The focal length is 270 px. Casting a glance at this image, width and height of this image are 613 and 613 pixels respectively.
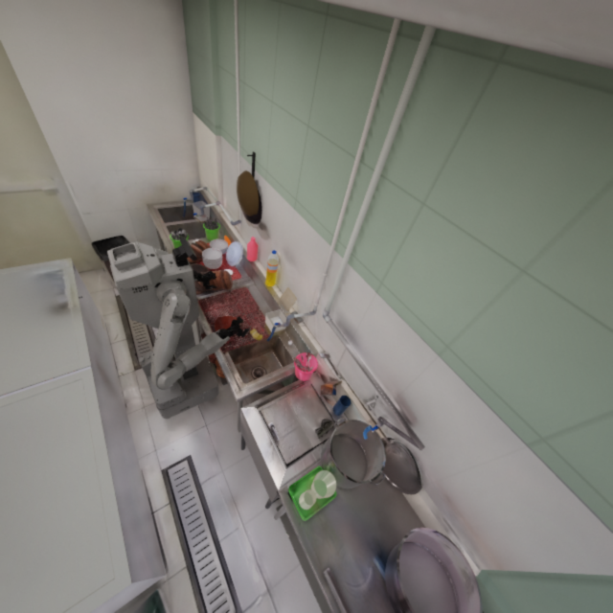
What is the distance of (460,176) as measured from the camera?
34.61 inches

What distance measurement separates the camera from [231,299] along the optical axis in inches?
91.68

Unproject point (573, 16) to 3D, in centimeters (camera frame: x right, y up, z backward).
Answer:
(22.3, 24.2, -22.8)

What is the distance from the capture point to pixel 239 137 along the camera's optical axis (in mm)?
2085

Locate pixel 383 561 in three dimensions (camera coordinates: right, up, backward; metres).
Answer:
(0.382, -1.266, -1.352)

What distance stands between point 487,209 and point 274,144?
137.0cm

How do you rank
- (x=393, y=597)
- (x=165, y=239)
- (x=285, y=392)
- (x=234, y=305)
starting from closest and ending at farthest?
(x=393, y=597) < (x=285, y=392) < (x=234, y=305) < (x=165, y=239)

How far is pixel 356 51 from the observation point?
105.6 cm

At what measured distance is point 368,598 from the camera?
4.117ft

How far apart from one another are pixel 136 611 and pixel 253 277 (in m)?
2.277

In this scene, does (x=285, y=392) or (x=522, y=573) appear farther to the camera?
(x=285, y=392)

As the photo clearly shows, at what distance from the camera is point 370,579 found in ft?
4.257

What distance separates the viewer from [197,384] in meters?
2.375

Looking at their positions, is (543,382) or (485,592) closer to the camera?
(543,382)

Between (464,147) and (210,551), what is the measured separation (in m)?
2.658

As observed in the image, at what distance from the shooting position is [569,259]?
0.717 meters

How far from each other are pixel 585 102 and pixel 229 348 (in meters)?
1.996
